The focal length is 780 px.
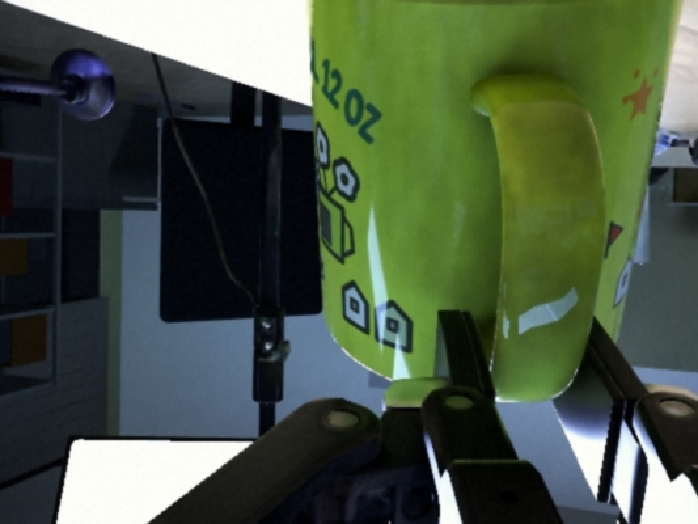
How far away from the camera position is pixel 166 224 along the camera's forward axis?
172.5 centimetres

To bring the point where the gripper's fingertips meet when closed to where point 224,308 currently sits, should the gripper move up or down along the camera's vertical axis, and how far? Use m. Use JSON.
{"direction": "down", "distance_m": 0.088}

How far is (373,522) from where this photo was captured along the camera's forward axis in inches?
4.69

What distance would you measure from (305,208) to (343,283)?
5.677ft

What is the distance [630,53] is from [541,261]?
0.054 meters

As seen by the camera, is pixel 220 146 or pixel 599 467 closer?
pixel 599 467

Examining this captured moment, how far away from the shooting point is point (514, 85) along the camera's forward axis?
0.473ft

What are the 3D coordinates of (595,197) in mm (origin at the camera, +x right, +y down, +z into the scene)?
(40, -11, 129)

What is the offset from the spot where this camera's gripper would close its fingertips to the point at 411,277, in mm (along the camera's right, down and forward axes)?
(-21, -17, 10)

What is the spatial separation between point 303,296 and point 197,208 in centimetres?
35.4

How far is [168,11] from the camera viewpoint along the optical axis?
1.034 feet

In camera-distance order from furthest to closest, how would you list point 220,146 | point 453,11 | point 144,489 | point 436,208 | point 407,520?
point 220,146
point 144,489
point 436,208
point 453,11
point 407,520

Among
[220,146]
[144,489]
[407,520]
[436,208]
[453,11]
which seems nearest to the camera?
[407,520]

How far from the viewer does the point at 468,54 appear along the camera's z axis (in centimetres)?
15.0

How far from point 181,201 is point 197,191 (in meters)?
0.043

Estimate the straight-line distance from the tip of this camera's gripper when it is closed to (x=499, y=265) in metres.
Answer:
0.020

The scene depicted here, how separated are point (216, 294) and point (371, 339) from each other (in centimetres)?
163.3

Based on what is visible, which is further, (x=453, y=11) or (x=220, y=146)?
(x=220, y=146)

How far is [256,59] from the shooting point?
1.352ft

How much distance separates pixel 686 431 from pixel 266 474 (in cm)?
6.2

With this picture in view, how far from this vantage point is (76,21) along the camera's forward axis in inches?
13.32

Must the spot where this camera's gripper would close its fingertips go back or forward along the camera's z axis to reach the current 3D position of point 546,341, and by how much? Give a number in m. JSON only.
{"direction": "back", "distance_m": 0.030}

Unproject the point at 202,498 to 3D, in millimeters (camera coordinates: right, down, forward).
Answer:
(-19, 30, 99)

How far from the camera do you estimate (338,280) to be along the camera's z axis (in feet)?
0.653

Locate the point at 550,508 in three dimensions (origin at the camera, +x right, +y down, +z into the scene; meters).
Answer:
(0.024, 0.029, 0.092)

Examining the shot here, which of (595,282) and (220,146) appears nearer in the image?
(595,282)

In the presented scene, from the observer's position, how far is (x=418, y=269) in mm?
177
